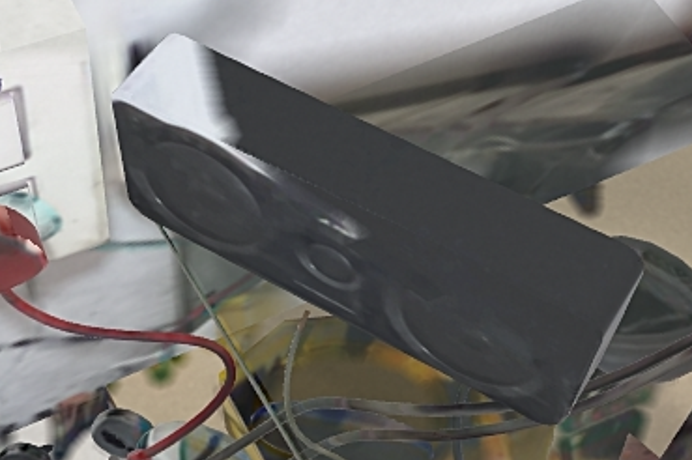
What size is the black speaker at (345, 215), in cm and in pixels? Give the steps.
True size ≈ 27.1 cm
Opposite edges: (110, 98), (607, 346)
Apparent size = √((607 − 110)² + (346 − 98)²) = 555 px
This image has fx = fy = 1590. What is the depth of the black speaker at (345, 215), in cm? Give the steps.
Depth = focal length × true size / apparent size = 1590 × 27.1 / 555 = 77.6 cm
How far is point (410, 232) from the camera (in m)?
0.73
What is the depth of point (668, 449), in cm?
79.0
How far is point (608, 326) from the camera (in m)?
0.72
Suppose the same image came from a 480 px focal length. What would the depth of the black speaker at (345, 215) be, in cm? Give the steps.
Depth = focal length × true size / apparent size = 480 × 27.1 / 555 = 23.4 cm
